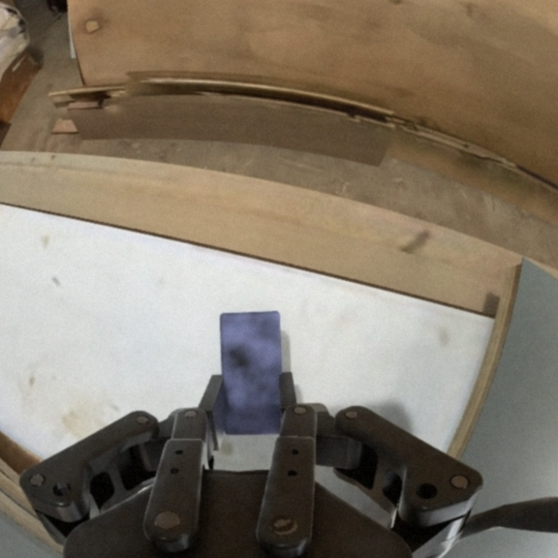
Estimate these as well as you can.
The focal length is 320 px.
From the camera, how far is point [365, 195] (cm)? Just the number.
105.0
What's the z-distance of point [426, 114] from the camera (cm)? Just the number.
89.4
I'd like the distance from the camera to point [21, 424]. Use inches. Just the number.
7.4
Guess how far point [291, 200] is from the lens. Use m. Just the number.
0.258
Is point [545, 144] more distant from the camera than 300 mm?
Yes.
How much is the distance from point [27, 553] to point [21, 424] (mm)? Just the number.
134
